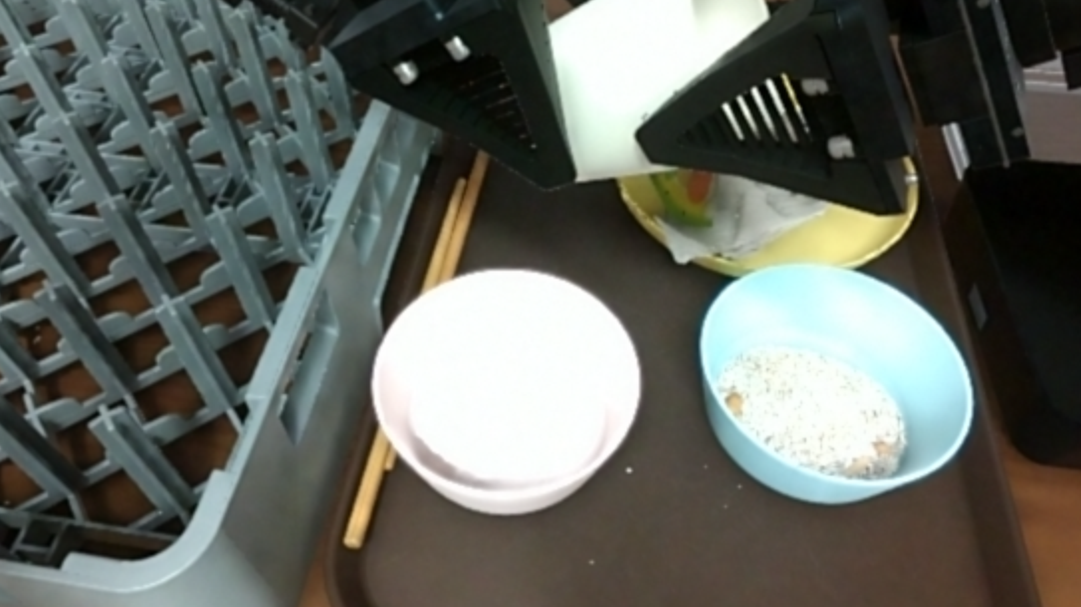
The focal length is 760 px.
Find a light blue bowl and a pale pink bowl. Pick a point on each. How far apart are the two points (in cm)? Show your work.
Light blue bowl: at (910, 339), depth ≈ 37.3 cm
Pale pink bowl: at (510, 393), depth ≈ 38.8 cm
Offset in the image plane ≈ 19.9 cm
Depth offset = 38.8 − 37.3 = 1.5 cm
Distance = √(offset in the image plane² + depth offset²) = √(19.9² + 1.5²) = 20.0 cm
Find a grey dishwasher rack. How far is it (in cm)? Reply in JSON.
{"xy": [44, 596], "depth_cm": 25.4}
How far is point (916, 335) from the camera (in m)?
0.370
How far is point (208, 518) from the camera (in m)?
0.250
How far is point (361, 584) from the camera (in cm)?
33.0
